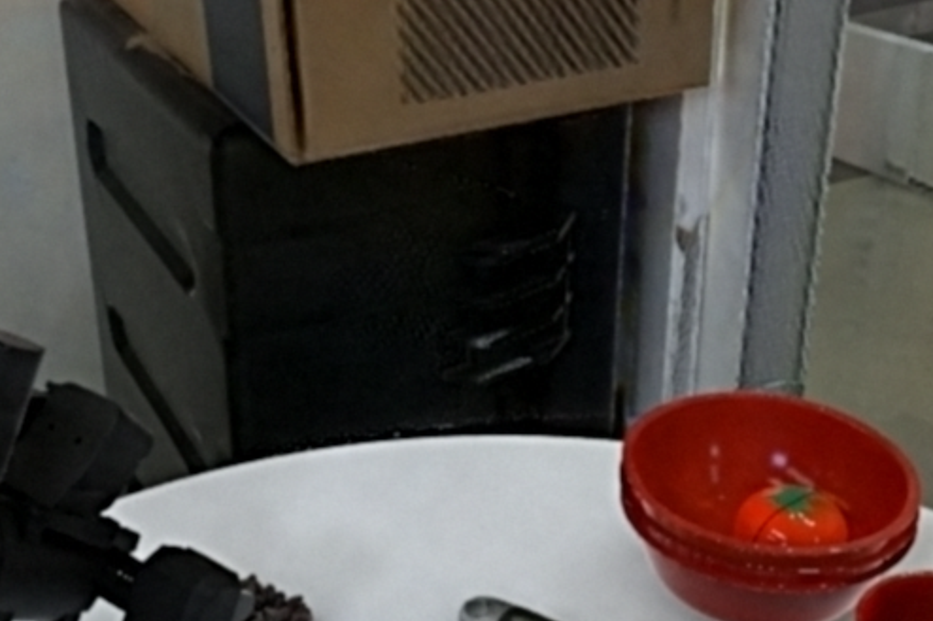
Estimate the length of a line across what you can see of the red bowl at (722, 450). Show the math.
Actual span ~ 15.9 cm
Opposite edges: (621, 449), (917, 508)
Apparent span = sqrt((917 - 621)**2 + (508 - 449)**2) = 302 px
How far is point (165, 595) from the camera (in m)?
0.595
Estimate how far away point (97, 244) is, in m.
1.443
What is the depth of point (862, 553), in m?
0.705
